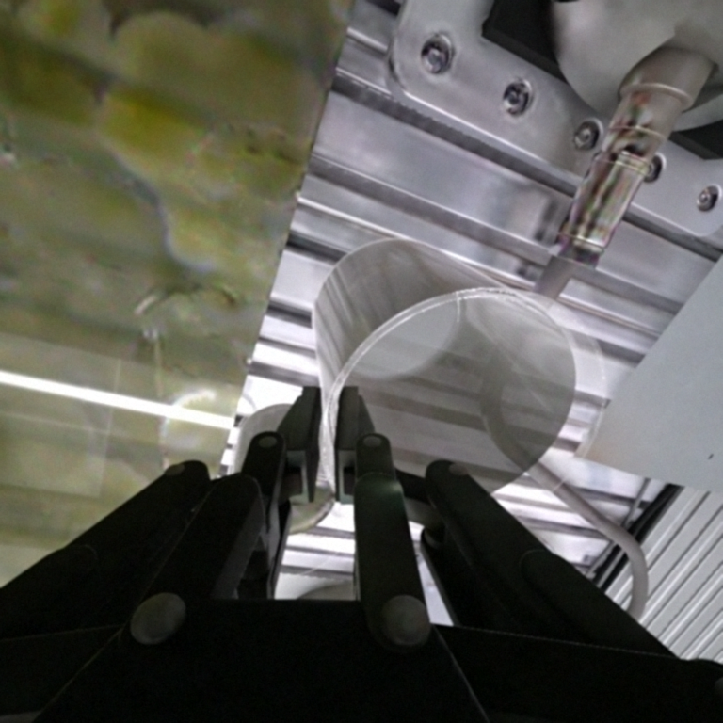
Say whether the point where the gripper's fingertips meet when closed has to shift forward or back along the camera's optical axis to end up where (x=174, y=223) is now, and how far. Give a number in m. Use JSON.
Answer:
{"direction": "forward", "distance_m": 0.066}

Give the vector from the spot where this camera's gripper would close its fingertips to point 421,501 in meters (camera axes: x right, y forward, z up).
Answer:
(0.025, -0.048, -0.018)

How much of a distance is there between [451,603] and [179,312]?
0.206 meters

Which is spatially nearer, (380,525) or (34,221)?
(380,525)

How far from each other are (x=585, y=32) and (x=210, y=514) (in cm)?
22.4

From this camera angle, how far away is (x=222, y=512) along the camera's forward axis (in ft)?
0.235

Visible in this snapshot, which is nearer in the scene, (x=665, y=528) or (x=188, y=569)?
(x=188, y=569)

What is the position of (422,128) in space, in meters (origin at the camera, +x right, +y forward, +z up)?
(0.033, 0.230, 0.128)

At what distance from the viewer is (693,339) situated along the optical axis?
0.280m

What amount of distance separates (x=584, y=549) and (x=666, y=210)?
0.294 metres

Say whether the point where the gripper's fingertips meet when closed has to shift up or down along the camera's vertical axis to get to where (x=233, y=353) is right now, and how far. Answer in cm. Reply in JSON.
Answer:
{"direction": "up", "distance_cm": 2.1}

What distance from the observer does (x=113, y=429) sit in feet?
0.846

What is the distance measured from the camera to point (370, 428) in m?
0.124

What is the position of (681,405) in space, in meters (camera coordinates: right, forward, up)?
(0.233, 0.305, -0.032)

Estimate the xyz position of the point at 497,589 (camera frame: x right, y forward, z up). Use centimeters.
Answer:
(2.4, 7.4, -4.1)

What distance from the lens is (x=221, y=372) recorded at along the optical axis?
254mm

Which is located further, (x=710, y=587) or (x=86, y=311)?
(x=710, y=587)

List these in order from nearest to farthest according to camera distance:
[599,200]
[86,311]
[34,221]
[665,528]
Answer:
1. [599,200]
2. [34,221]
3. [86,311]
4. [665,528]

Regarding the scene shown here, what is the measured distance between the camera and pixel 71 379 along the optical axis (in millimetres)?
241

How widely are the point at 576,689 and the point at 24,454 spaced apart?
12.15 inches

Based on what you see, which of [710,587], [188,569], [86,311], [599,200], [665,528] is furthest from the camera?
[710,587]

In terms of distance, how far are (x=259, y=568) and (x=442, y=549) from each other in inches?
1.72

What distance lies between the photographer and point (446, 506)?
0.294 feet

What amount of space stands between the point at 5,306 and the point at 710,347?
0.427 metres

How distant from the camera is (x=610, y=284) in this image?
0.948ft

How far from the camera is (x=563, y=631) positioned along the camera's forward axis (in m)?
0.065

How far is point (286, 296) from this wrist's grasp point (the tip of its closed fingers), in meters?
0.112
